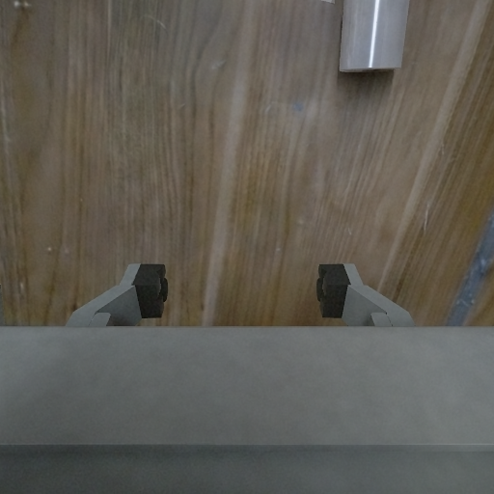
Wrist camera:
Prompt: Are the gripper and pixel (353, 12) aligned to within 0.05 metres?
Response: no

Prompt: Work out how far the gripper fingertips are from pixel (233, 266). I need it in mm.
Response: about 207 millimetres

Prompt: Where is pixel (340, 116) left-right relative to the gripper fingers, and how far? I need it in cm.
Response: 8.2 centimetres right

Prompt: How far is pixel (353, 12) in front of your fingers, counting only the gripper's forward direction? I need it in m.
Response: about 0.170 metres

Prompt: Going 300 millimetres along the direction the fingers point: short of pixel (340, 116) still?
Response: no

